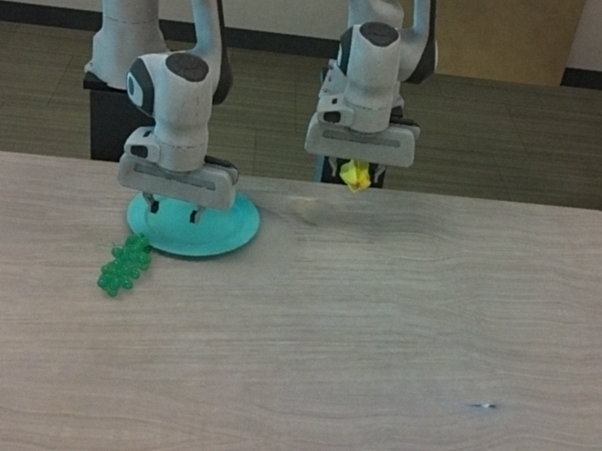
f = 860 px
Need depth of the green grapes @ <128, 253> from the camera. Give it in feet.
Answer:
roughly 4.8 feet
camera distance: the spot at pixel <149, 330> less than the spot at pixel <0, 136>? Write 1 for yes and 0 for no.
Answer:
1
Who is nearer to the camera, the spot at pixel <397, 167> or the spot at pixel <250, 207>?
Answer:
the spot at pixel <250, 207>
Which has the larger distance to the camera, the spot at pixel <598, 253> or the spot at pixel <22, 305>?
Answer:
the spot at pixel <598, 253>
